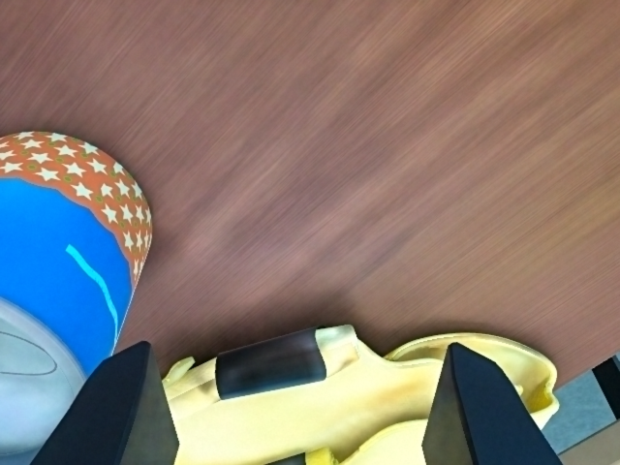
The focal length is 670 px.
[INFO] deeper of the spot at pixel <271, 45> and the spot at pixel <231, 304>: The spot at pixel <231, 304>
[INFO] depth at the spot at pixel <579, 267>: 228 millimetres
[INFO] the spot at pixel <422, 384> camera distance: 238 millimetres
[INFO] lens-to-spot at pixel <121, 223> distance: 189 millimetres
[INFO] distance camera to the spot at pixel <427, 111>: 198 millimetres
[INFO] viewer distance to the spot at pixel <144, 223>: 207 millimetres
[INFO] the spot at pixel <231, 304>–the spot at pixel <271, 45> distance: 93 millimetres
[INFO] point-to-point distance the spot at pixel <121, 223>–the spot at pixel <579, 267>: 150 millimetres
